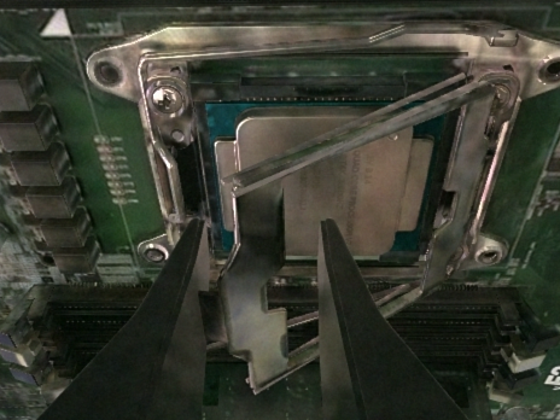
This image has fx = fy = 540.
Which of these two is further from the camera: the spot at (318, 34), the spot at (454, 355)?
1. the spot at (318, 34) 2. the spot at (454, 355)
2.
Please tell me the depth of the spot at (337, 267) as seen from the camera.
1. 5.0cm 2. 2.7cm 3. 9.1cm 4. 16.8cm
3.
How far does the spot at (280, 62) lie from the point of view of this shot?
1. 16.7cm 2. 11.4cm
2.
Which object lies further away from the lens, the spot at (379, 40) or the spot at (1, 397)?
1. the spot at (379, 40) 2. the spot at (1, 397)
2.
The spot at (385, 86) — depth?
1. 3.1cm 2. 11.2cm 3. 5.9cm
2.
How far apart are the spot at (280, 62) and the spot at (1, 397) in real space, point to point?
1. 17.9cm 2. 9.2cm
1.
